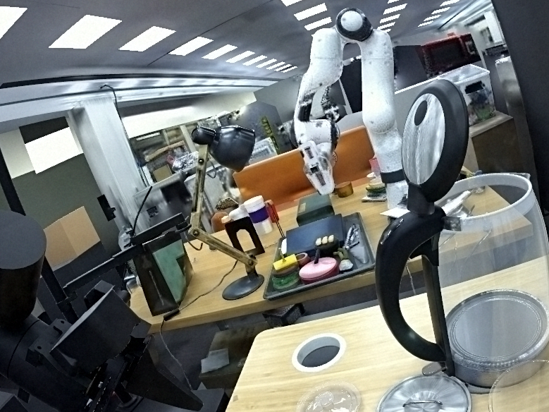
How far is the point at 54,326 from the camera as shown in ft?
0.746

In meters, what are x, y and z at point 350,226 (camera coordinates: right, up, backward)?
(0.260, -0.070, -1.205)

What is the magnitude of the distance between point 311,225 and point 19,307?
3.700ft

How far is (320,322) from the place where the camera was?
0.632 metres

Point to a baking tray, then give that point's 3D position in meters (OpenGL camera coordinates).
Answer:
(354, 217), at (0.294, -0.042, -1.303)

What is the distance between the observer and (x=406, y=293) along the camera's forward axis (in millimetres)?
1780

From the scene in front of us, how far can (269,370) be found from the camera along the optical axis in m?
0.554

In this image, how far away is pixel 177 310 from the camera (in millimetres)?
1102

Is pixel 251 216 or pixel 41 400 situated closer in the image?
pixel 41 400

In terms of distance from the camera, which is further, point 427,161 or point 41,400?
point 427,161

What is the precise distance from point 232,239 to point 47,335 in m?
1.124

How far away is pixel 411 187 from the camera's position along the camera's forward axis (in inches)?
13.35

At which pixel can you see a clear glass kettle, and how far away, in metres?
[495,216], 0.287 metres

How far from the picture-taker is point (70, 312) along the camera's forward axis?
0.649 metres

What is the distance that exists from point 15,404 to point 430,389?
1.056 meters

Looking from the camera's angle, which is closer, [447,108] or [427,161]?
[447,108]

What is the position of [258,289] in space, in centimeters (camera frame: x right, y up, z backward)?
(-5.0, -25.2, -106.4)

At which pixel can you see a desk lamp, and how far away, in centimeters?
(236, 154), 105.5 centimeters

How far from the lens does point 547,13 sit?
3.656ft

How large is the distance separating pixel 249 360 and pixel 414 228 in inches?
16.37
